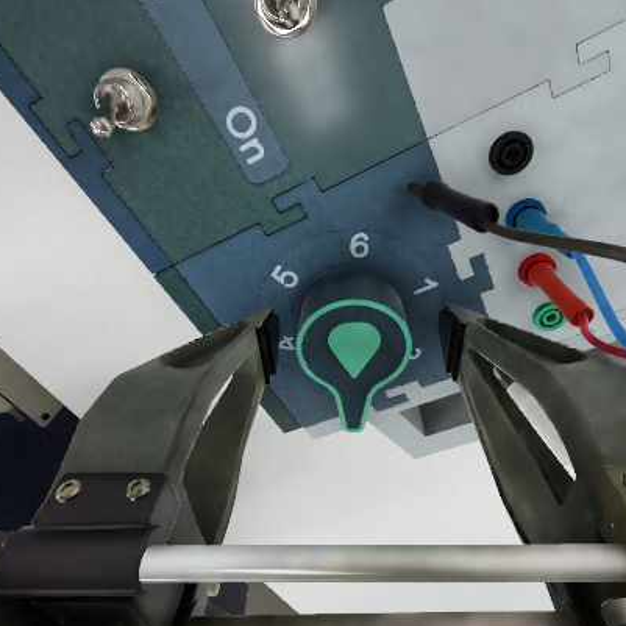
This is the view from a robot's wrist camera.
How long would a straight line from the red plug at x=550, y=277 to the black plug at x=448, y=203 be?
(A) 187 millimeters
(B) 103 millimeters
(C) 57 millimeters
C
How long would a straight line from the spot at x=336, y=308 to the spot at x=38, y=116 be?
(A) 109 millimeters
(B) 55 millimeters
A
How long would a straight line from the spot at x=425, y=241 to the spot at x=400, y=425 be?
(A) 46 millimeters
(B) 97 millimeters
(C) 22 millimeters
B
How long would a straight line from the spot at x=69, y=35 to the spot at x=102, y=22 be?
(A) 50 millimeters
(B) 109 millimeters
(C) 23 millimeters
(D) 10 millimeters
D
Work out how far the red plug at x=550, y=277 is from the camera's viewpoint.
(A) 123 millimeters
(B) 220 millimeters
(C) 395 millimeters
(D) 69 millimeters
A
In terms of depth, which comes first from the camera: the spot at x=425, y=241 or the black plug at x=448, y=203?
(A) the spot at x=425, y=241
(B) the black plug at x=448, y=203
B
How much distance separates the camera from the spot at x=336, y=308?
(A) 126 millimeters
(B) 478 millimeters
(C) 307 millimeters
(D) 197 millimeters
A
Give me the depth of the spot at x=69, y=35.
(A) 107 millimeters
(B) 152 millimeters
A
